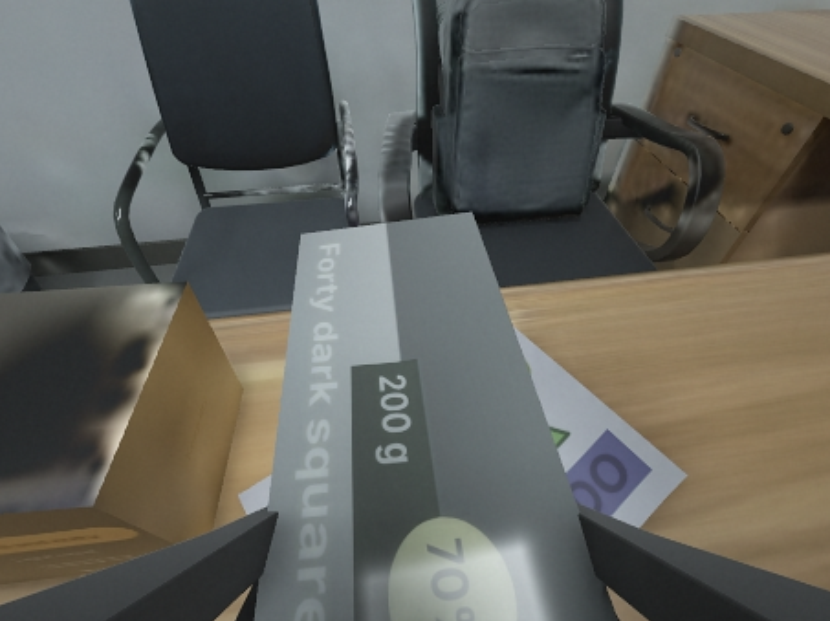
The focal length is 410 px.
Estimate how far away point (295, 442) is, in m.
0.095
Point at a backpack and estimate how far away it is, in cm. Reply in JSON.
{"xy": [521, 110], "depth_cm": 80.9}
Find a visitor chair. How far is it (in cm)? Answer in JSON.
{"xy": [250, 41], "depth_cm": 90.7}
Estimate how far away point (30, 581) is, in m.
0.194
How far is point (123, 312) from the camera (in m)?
0.182
